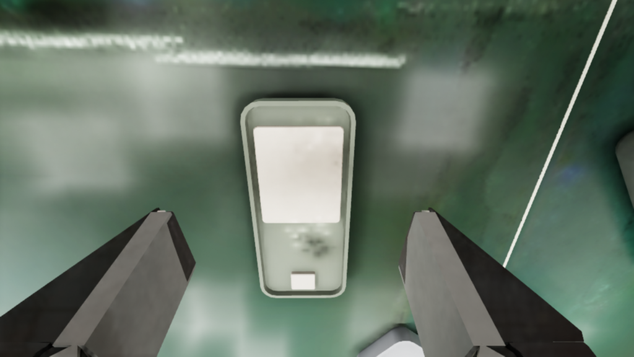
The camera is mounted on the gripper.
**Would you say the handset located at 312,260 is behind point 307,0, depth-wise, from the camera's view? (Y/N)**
Y

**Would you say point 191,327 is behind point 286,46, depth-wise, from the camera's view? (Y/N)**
Y

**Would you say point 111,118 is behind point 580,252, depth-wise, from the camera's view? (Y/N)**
N

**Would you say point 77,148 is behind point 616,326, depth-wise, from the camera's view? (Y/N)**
N

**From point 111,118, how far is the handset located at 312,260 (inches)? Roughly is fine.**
A straight line from point 111,118 to the handset located at 312,260 would be 5 in long.

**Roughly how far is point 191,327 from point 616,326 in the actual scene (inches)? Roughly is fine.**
The 3D distance between point 191,327 and point 616,326 comes to 12 in.

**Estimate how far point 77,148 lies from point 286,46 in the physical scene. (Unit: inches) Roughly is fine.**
The vector from point 286,46 to point 77,148 has a length of 5 in.

